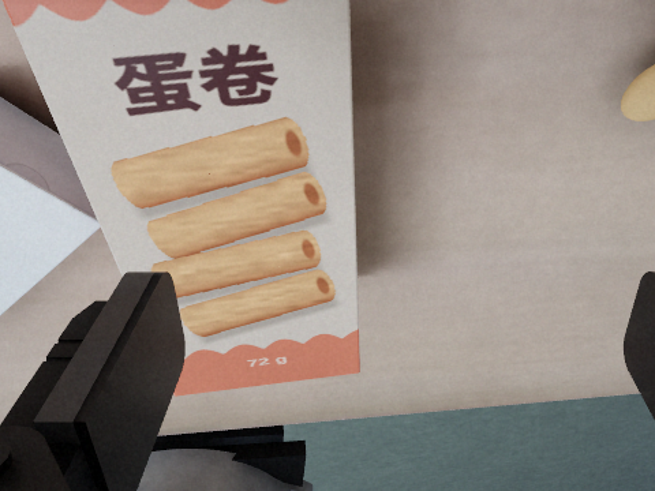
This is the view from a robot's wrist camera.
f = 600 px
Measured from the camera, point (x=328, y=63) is 6.6 inches away.
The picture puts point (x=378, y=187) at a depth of 10.7 inches.
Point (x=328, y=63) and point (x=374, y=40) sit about 2.6 inches from each other.
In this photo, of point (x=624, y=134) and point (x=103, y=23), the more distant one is point (x=624, y=134).
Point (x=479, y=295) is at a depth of 13.1 inches.
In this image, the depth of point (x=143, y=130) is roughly 7.0 inches.
